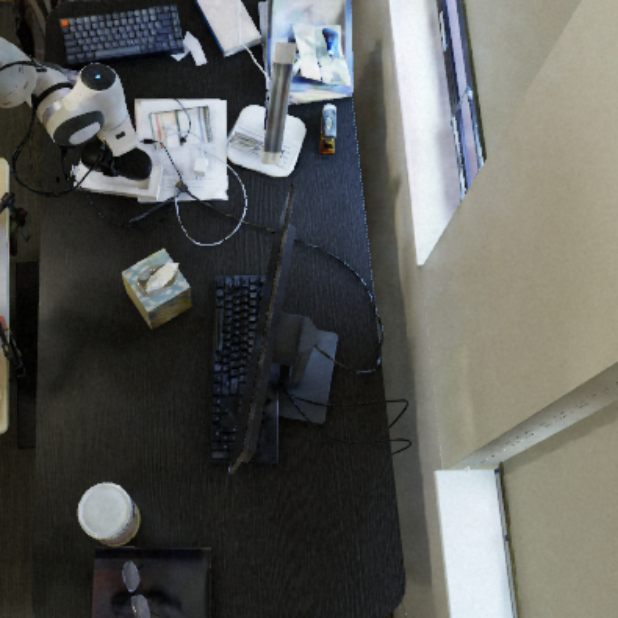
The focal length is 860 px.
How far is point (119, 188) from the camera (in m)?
2.10
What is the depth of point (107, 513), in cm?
166.0
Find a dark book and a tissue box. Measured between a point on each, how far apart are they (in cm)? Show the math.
Dark book: at (165, 593), depth ≈ 176.0 cm
Tissue box: at (166, 299), depth ≈ 188.8 cm
Difference in the image plane ≈ 60.7 cm
Depth difference = 188.8 - 176.0 = 12.8 cm
Distance = √(difference in the image plane² + depth difference²) = √(60.7² + 12.8²) = 62.0 cm
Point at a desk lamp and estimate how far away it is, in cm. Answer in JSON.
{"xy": [277, 124], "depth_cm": 195.3}
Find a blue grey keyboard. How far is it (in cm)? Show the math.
Pixel: (105, 41)
Opposite edges: (62, 44), (179, 28)
Apparent span = √((179 - 62)² + (44 - 28)²) = 118 px
True span ≈ 30.3 cm
Depth = focal length × true span / apparent span = 860 × 30.3 / 118 = 220.8 cm
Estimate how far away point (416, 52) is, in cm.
221.5
